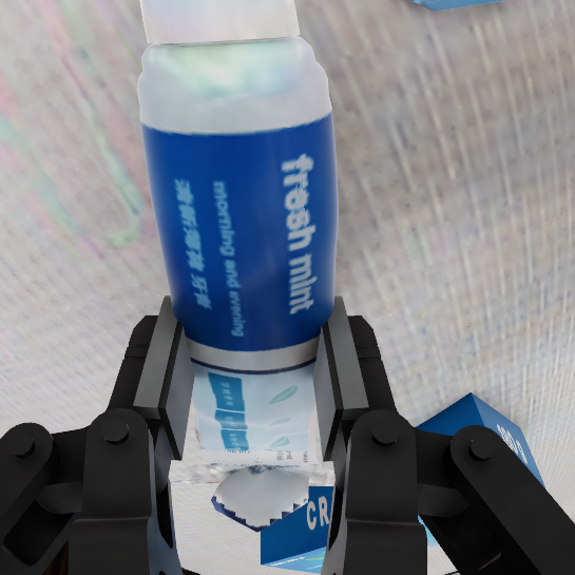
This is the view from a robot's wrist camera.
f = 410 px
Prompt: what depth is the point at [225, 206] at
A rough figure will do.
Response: Somewhere near 6 centimeters.

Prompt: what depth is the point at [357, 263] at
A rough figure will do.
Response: Somewhere near 17 centimeters.

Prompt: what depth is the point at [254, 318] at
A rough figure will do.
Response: Somewhere near 8 centimeters.

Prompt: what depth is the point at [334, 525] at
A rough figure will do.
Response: Somewhere near 7 centimeters.

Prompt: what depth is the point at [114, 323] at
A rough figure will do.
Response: Somewhere near 18 centimeters.

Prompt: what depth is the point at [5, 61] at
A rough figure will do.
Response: Somewhere near 10 centimeters.

